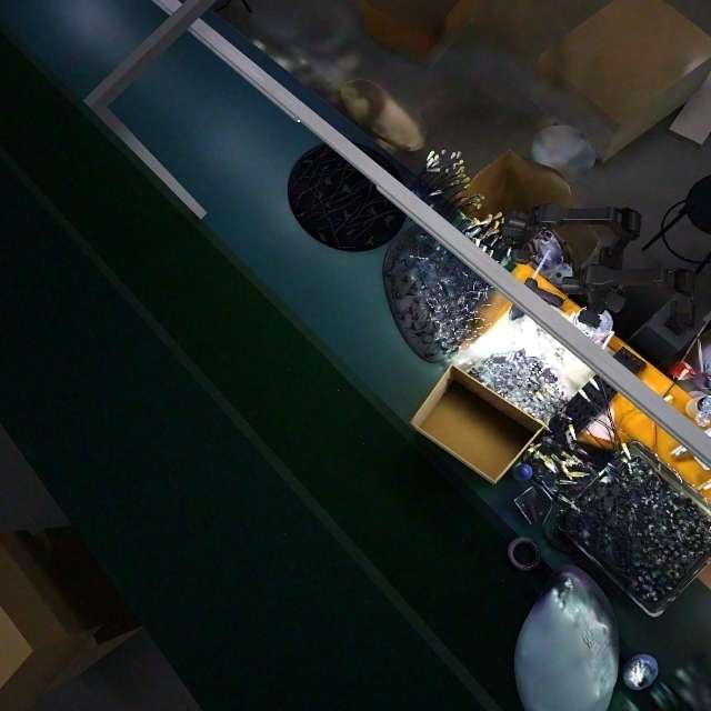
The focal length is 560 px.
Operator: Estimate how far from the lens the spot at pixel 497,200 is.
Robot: around 283 centimetres
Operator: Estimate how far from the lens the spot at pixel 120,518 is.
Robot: around 222 centimetres
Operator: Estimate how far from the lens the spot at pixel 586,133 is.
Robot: around 291 centimetres
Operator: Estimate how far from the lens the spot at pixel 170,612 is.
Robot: around 210 centimetres
